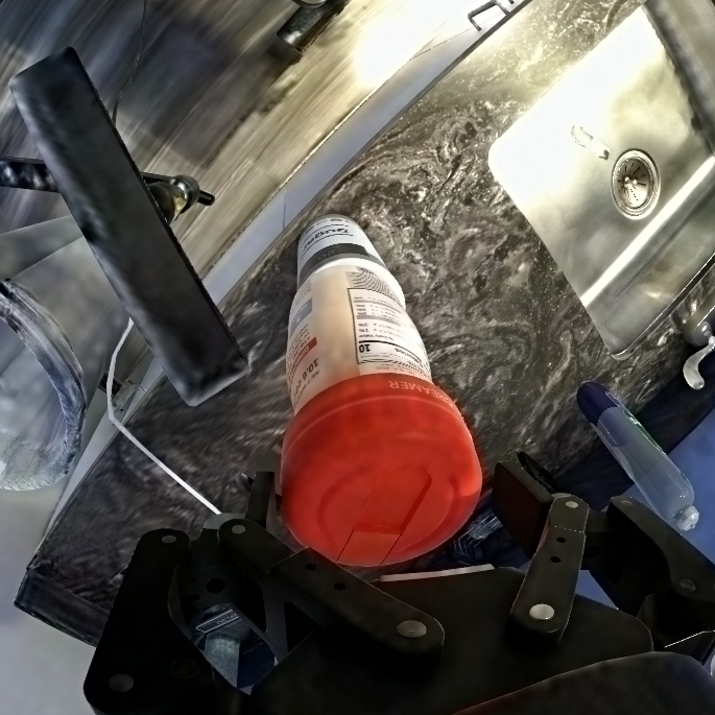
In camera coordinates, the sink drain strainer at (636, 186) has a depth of 614 mm.
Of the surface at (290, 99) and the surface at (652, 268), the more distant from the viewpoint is the surface at (290, 99).
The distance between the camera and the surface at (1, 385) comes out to 876 mm.
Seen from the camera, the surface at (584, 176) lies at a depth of 577 mm.
